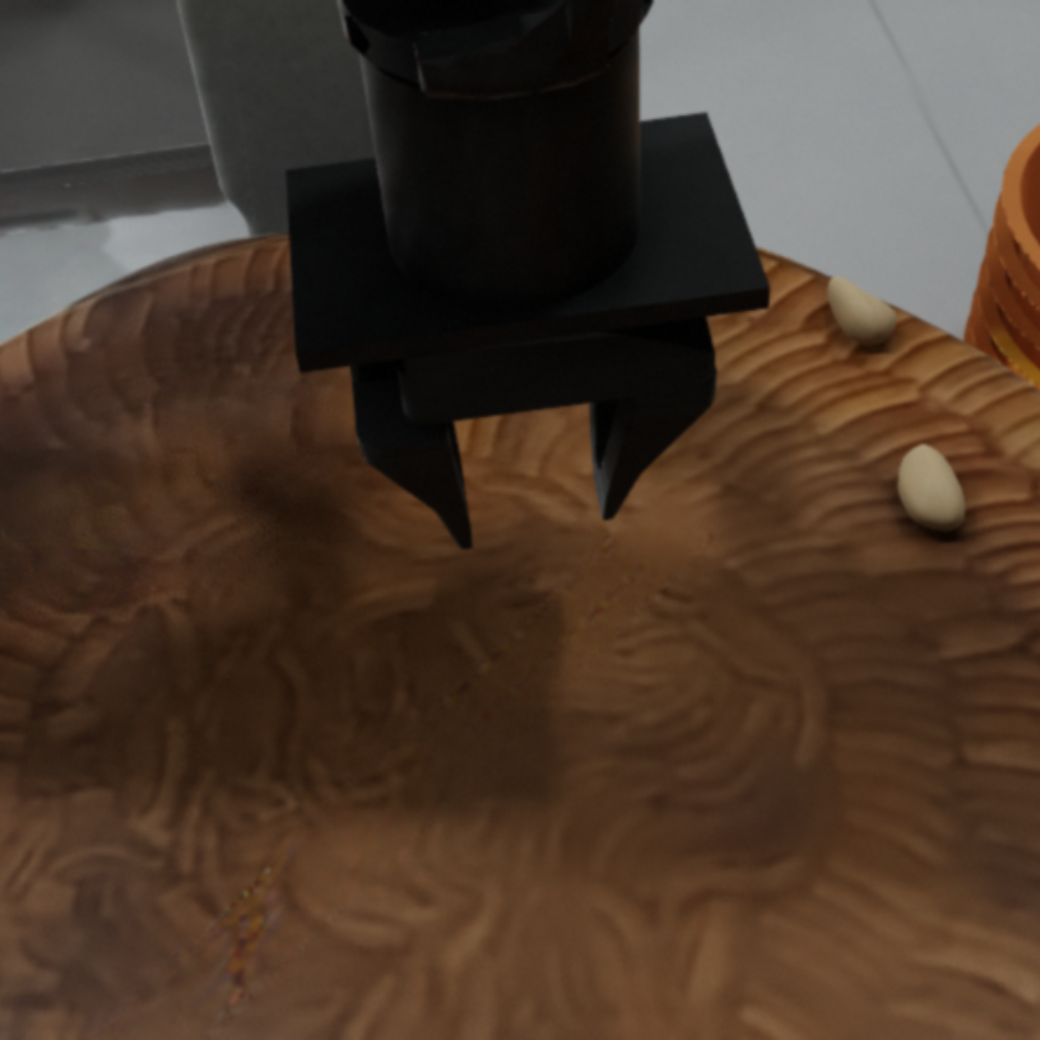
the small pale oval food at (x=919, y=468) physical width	0.7 inches
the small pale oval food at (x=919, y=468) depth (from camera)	18.2 inches
